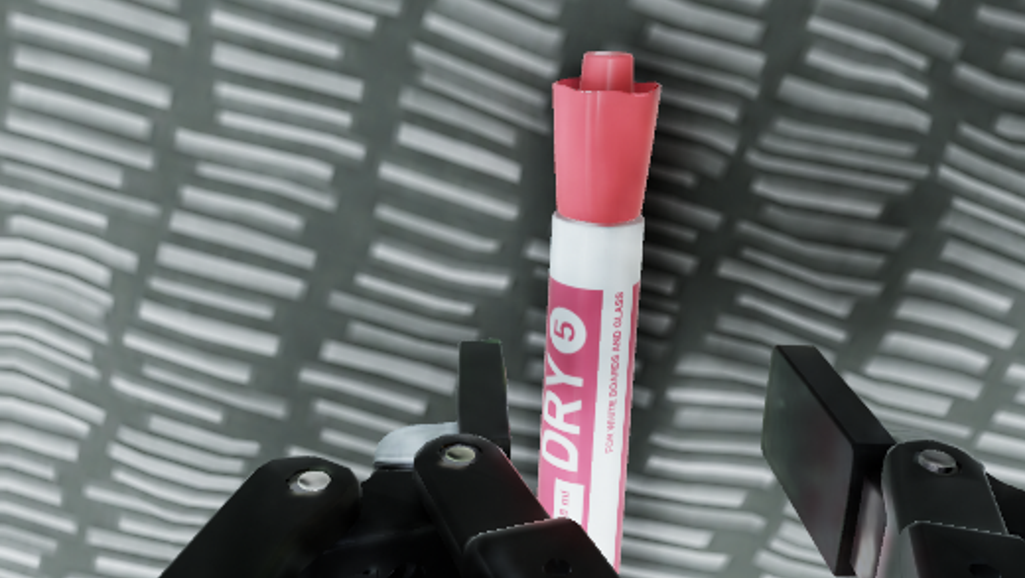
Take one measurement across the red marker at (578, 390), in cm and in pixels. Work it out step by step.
Physical span ≈ 1.7 cm
Edge pixels: (544, 388), (632, 394)
Span in pixels = √((632 - 544)² + (394 - 388)²) = 88 px
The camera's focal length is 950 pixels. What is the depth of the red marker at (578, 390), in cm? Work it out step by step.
Depth = focal length × physical span / span in pixels = 950 × 1.7 / 88 = 18.4 cm
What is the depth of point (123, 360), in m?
0.188
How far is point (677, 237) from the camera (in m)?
0.184
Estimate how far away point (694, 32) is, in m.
0.171
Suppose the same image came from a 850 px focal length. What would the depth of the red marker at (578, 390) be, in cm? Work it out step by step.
Depth = focal length × physical span / span in pixels = 850 × 1.7 / 88 = 16.4 cm
